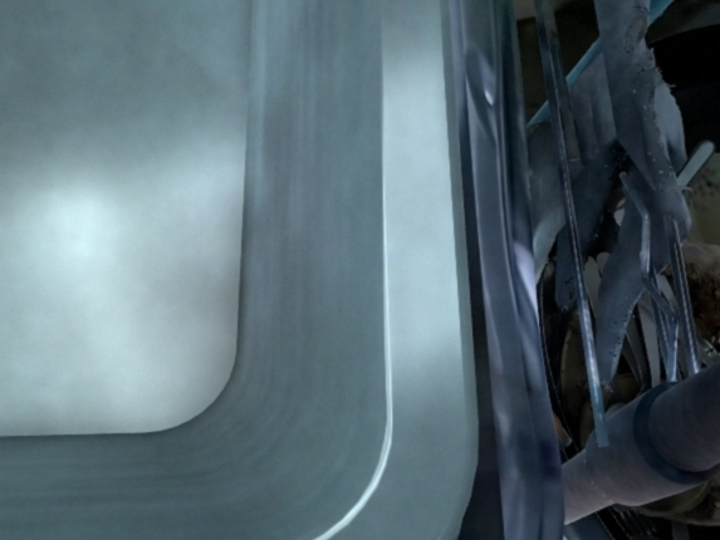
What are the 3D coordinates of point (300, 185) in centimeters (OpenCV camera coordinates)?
(-1.0, -1.4, 13.5)

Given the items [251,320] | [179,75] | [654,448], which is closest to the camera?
[251,320]

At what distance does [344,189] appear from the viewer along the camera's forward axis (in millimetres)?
118

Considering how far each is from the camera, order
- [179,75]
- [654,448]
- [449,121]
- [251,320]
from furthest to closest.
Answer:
[654,448] > [179,75] > [251,320] > [449,121]

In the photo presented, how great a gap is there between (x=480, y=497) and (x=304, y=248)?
0.078m

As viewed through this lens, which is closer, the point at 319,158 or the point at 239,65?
the point at 319,158

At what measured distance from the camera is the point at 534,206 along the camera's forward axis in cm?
31.3

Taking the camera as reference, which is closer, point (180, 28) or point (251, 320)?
point (251, 320)

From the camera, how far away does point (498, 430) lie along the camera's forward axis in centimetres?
20.6

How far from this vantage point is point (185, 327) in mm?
153

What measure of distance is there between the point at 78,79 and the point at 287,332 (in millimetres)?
80

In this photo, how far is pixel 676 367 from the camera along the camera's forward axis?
27.7 cm

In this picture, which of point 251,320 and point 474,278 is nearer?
point 251,320

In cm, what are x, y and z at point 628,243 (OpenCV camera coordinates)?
(11.1, -1.1, 31.6)

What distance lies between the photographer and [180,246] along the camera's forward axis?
0.523ft

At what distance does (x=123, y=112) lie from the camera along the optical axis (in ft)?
0.560

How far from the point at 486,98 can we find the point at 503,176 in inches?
1.15

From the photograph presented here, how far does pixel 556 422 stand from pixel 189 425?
0.347 m

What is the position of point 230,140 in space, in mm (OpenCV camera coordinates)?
(-26, -27, 169)

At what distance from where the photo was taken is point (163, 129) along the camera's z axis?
17.0 centimetres

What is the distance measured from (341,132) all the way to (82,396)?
6.8cm

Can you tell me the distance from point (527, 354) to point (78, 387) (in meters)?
0.143

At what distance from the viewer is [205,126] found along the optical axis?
170 millimetres
